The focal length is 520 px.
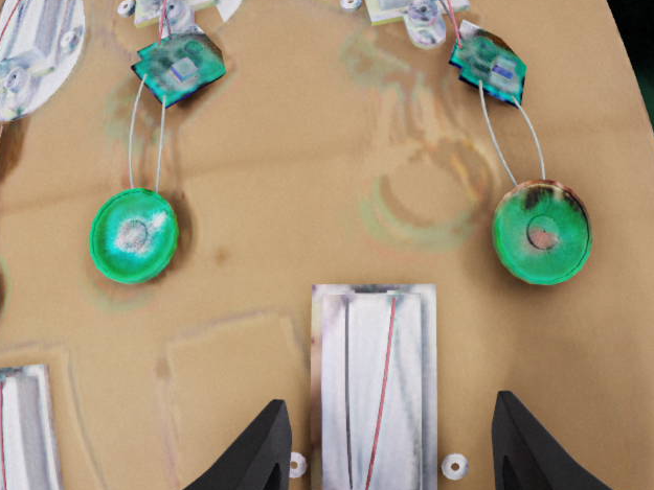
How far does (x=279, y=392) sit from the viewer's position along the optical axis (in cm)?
13.9

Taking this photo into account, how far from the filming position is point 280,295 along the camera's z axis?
0.146 meters

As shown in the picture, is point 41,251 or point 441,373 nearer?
point 441,373

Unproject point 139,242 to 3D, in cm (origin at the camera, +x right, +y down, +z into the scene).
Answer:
(-5.6, -0.1, 14.7)

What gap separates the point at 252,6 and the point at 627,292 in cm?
15.8

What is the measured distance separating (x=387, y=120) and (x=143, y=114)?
0.273 feet

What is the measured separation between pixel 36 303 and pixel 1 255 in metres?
0.026

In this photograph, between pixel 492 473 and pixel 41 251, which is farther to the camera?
pixel 41 251

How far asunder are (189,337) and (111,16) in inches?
5.22

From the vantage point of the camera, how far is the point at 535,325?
0.439 feet

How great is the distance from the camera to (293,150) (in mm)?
156

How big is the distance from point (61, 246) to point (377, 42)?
0.411 ft

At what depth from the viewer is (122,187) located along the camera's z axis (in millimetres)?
161

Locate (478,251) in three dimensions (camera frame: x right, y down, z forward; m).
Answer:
(0.043, 0.002, 0.141)

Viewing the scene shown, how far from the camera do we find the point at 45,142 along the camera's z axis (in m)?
0.171

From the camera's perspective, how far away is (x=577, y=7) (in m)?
0.157

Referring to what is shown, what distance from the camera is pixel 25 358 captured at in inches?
6.00

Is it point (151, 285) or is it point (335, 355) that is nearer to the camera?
point (335, 355)

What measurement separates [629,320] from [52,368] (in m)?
0.180

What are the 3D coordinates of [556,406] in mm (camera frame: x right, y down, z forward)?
(63, 45, 127)

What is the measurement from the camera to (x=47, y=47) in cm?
17.7
